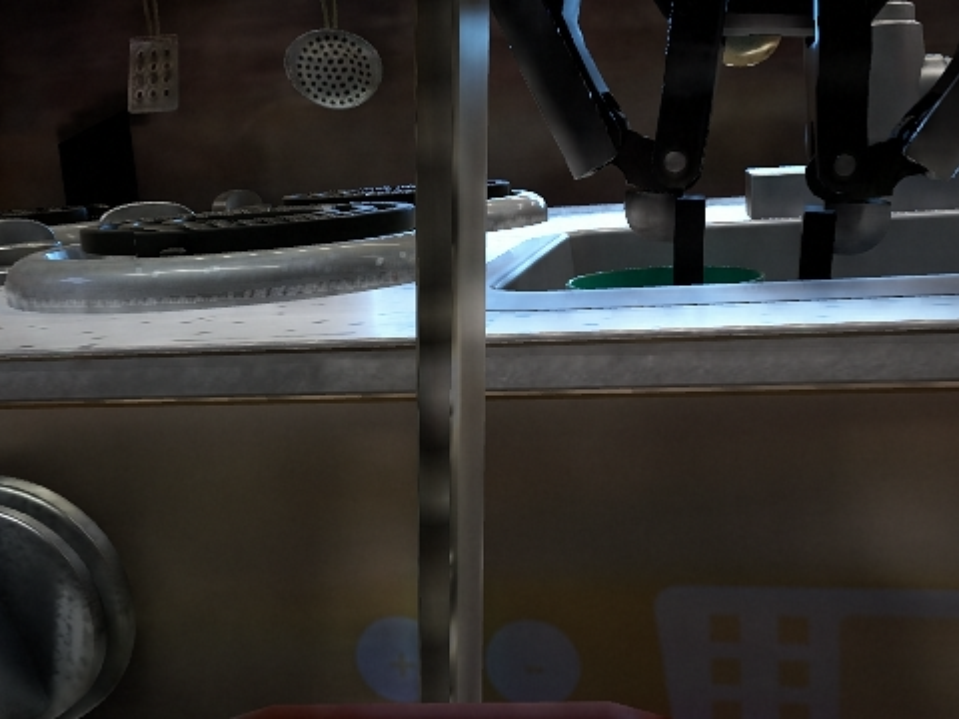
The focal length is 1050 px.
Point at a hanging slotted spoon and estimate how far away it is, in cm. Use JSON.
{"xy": [328, 82], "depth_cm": 51.3}
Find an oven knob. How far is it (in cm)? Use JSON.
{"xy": [24, 606], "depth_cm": 20.8}
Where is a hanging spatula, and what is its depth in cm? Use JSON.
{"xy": [160, 44], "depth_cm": 52.9}
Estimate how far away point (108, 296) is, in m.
0.253
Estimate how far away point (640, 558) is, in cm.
19.0
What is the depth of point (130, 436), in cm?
20.6
